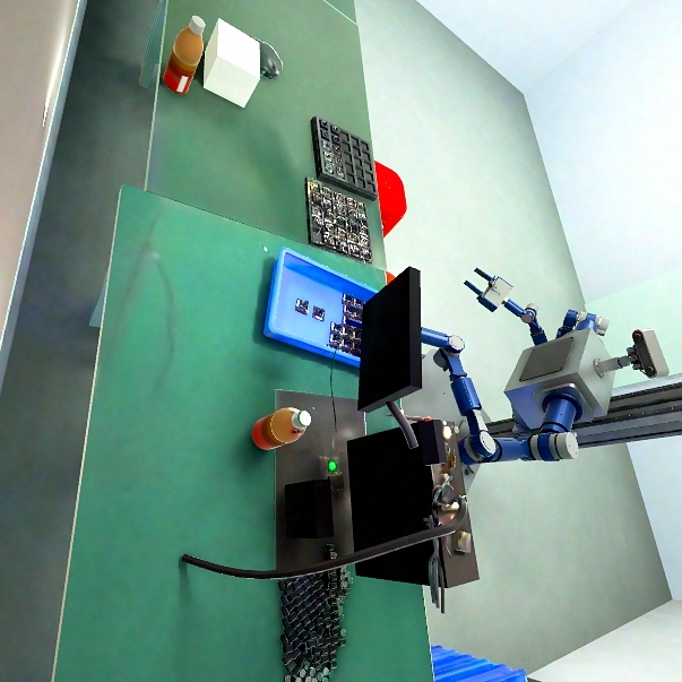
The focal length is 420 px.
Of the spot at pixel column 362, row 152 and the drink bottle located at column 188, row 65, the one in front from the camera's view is the drink bottle located at column 188, row 65.
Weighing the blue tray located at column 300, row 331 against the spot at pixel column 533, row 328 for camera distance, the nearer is the blue tray located at column 300, row 331.
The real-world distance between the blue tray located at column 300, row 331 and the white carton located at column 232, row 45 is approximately 82 centimetres.
